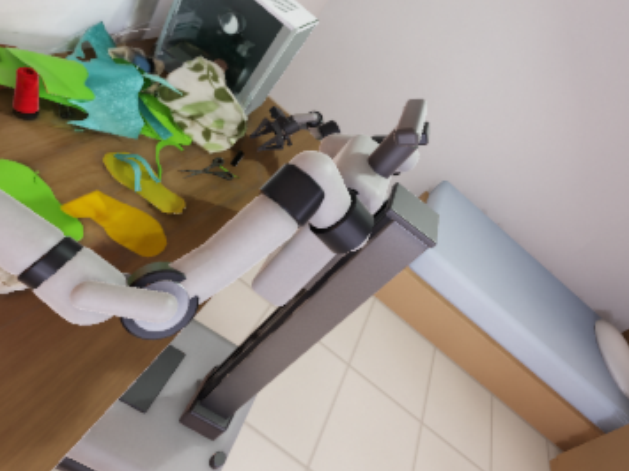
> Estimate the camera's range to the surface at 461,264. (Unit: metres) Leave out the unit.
2.25
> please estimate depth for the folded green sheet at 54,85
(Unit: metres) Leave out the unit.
1.05
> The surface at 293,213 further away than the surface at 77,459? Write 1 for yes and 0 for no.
0
